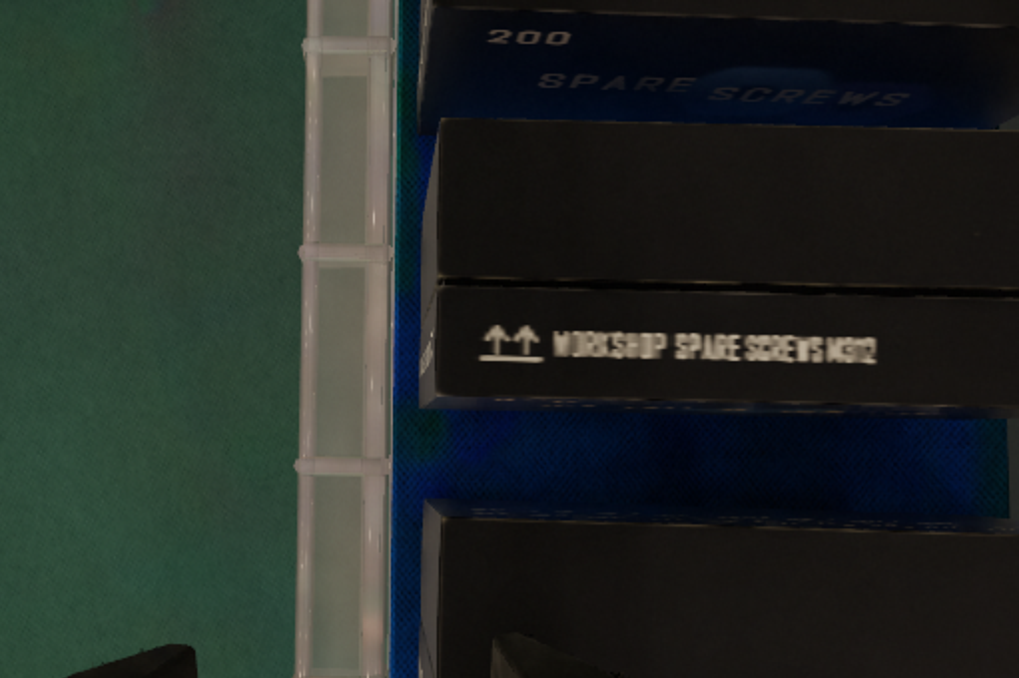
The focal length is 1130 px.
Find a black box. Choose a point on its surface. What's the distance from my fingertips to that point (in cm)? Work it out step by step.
Where the fingertips would meet: pixel (318, 666), depth ≈ 14.8 cm
Black box: pixel (597, 190), depth ≈ 20.9 cm
Forward = object depth − fingertip depth = 20.9 − 14.8 = 6.1 cm
Right of the fingertips ≈ 4.7 cm
Down from the fingertips ≈ -7.2 cm
Distance = √(forward² + right² + down²) = √(6.1² + 4.7² + (-7.2)²) = 10.5 cm
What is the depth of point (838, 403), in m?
0.207
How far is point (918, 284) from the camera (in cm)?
20.9
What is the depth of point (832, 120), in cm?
27.6
